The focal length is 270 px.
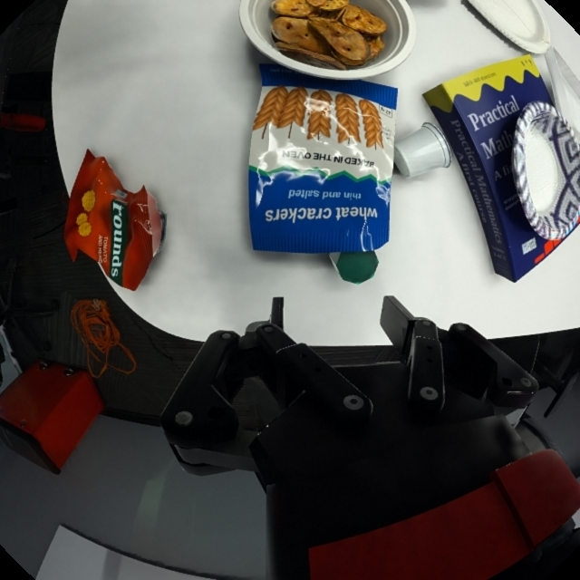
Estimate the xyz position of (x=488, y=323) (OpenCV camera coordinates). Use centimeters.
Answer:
(28.9, 4.8, 30.9)

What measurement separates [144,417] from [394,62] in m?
1.851

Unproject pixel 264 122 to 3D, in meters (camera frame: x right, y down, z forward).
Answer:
(-0.023, -0.147, 0.202)

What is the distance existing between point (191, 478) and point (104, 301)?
967 millimetres

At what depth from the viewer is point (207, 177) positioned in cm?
24.0

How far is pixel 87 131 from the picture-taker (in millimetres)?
208

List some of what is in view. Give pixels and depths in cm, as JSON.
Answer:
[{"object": "small white container", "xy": [431, 146], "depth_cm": 19.1}, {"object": "blue white snack bag", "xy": [349, 143], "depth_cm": 20.5}, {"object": "patterned paper bowl", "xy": [552, 177], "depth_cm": 18.7}, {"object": "red snack bag", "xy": [98, 206], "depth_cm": 21.5}, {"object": "brown snack", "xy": [340, 42], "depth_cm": 16.0}]

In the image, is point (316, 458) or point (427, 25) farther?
point (427, 25)

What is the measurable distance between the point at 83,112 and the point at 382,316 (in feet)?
1.259

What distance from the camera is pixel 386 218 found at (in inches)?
8.44

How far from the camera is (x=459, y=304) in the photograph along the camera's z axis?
0.973ft

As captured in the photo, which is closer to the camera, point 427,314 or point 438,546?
point 438,546

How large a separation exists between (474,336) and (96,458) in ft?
5.704

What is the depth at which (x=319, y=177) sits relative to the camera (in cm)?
22.1

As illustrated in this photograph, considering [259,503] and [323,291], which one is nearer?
[323,291]

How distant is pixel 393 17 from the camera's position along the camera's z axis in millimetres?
141

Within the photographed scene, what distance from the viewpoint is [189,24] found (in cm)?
17.1

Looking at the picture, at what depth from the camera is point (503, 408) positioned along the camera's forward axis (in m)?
0.072
